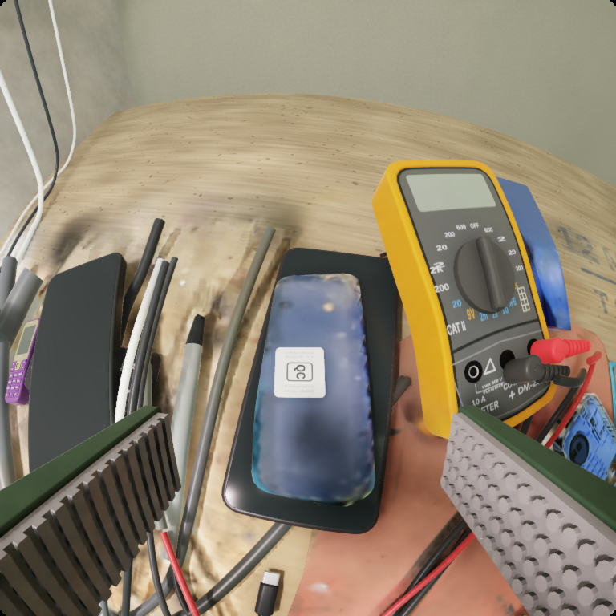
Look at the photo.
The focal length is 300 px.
[INFO] the yellow digital multimeter at (431, 217) range from camera: 13 centimeters
[INFO] distance from camera to the charging cable plug at (270, 579): 10 centimeters
[INFO] the dark blue device casing at (320, 457) camera distance: 12 centimeters
[INFO] depth at the point at (321, 565): 11 centimeters
[INFO] distance from camera to the point at (425, 222): 13 centimeters
[INFO] the point at (30, 327) or the point at (514, 336) in front: the point at (514, 336)
